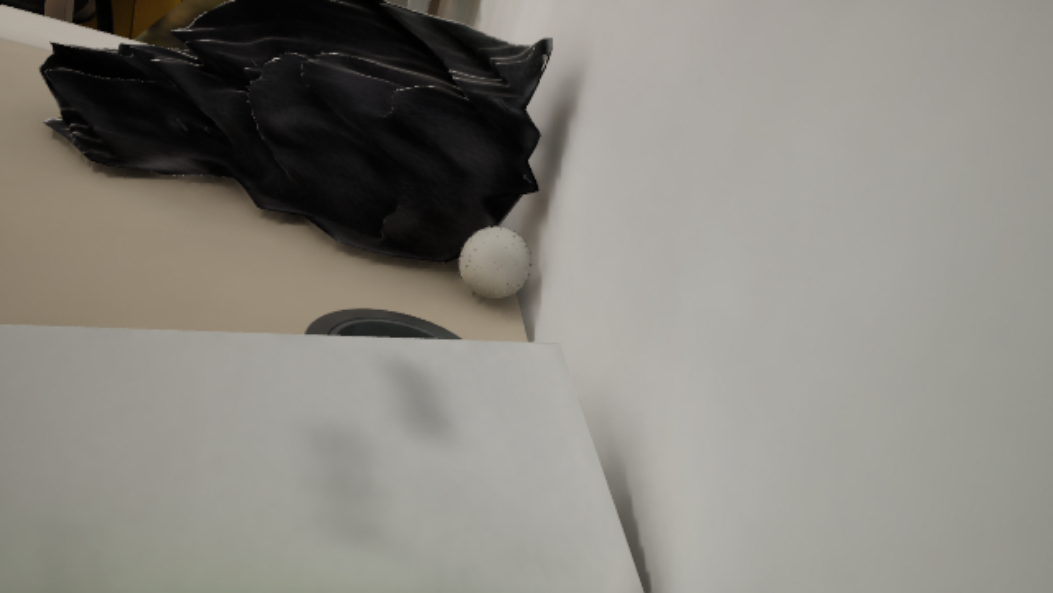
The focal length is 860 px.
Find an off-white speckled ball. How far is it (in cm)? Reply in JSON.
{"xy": [505, 272], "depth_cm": 44.1}
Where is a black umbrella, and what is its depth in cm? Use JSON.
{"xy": [403, 178], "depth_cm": 47.2}
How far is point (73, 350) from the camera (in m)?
0.21
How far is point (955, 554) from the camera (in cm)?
13.4
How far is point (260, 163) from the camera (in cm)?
49.1
